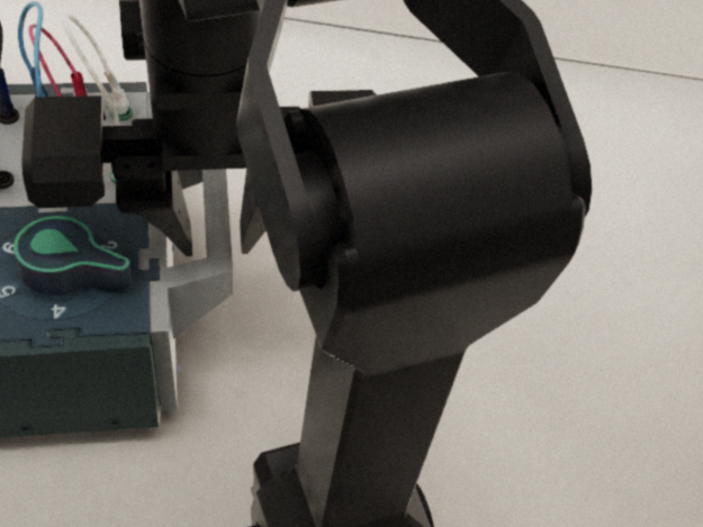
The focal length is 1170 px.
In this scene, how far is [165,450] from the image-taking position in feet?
2.27

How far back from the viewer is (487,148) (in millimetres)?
293

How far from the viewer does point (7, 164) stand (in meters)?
0.72

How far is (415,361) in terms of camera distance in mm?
359

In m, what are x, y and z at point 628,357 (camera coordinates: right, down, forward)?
(0.182, 0.062, 0.755)

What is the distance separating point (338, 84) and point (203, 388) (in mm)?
307

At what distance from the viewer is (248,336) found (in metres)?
0.75

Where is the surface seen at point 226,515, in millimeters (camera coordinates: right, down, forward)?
(-71, 144, 663)

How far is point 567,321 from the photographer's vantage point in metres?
0.77

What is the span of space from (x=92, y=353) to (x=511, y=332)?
278 mm

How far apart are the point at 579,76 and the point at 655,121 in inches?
2.93

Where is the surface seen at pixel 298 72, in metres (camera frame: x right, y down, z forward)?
(-0.041, -0.149, 0.932)

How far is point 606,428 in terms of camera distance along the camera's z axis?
71.6cm

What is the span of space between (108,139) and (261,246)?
0.21 meters

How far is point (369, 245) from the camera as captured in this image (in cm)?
28.5

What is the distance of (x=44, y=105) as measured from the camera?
617 millimetres
